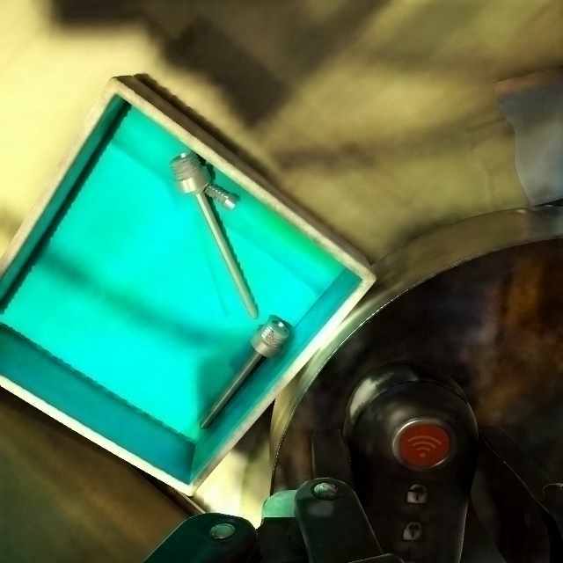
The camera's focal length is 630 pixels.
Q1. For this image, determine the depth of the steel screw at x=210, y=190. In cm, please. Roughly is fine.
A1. 14

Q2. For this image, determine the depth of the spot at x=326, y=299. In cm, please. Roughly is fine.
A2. 15

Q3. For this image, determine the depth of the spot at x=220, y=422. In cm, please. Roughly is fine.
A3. 16

